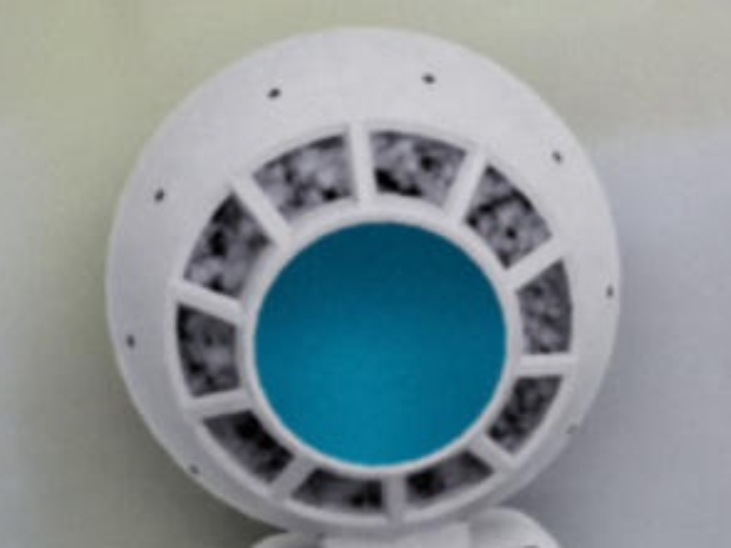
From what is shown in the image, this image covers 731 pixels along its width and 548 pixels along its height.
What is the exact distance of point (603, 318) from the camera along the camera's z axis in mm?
162

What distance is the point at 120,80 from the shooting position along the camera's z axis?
21.4 cm

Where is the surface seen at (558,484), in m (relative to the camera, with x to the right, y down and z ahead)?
(0.029, 0.032, 0.208)

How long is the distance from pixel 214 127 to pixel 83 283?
0.203 ft

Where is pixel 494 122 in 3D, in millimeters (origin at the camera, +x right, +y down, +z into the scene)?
(15, -17, 155)

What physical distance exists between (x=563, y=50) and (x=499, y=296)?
0.08 metres

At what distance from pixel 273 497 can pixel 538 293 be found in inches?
1.52

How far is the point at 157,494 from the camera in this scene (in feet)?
0.68

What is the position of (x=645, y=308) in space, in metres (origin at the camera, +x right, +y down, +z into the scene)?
(0.043, 0.005, 0.212)

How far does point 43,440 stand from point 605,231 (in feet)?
0.31

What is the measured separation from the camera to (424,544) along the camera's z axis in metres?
0.17

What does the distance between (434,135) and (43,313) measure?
0.274ft

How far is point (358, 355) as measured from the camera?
0.489 ft

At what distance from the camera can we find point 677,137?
21.5cm

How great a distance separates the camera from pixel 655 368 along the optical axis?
0.21 m

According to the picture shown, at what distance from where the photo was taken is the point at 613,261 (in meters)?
0.17

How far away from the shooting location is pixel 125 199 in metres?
0.17

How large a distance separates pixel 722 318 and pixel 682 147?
2.8 centimetres
